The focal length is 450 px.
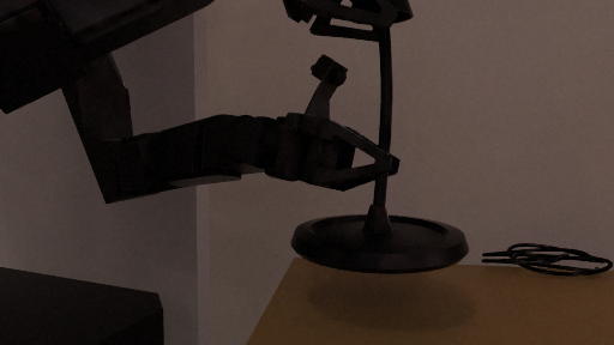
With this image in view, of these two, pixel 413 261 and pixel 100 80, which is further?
pixel 100 80

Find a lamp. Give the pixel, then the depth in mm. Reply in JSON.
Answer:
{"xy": [360, 241], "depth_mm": 393}

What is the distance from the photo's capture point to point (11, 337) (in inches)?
28.33

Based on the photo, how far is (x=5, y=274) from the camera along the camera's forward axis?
1.027 metres

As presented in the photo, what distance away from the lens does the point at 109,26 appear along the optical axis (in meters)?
0.398

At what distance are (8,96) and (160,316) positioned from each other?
0.562 meters

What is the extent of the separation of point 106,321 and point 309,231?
0.548m

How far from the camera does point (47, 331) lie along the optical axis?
0.742 metres

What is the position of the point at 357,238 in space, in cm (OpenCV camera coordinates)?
(4.5, 5.9, 40.0)

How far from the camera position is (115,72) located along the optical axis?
769mm

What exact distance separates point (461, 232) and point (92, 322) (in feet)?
2.159

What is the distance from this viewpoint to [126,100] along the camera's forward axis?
0.786 m

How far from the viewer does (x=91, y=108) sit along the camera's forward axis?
0.741 m

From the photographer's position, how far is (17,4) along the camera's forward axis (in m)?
0.333

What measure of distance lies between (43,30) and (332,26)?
269mm

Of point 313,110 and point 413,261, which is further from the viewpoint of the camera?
point 313,110

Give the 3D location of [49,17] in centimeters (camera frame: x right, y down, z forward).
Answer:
(-20.2, -12.2, 35.5)

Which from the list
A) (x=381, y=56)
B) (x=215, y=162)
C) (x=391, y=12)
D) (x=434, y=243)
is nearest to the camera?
(x=434, y=243)
